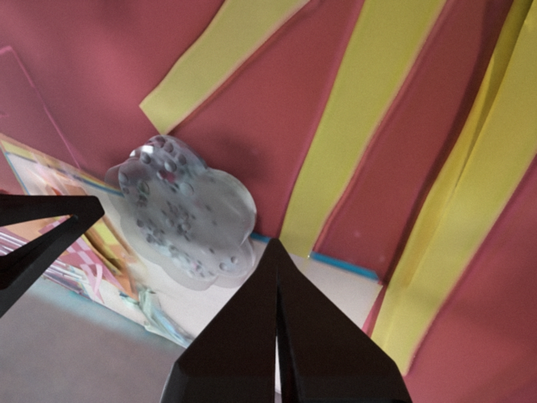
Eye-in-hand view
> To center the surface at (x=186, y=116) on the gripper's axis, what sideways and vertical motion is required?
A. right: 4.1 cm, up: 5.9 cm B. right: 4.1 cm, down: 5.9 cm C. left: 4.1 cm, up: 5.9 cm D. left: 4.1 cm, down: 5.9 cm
C
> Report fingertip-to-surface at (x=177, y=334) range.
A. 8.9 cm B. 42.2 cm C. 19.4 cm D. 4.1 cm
C
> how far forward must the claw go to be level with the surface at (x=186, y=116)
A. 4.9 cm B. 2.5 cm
B
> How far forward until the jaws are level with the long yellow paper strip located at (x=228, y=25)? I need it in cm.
1.5 cm
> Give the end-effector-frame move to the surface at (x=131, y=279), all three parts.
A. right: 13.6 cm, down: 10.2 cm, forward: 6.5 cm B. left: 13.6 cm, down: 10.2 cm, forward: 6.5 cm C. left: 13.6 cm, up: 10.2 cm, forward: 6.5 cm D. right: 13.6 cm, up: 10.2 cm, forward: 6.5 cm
B
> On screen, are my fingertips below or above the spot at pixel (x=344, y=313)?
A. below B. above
B
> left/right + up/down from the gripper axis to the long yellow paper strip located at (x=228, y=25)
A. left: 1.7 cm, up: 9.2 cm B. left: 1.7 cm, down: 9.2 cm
A
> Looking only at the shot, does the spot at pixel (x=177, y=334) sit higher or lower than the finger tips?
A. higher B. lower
B
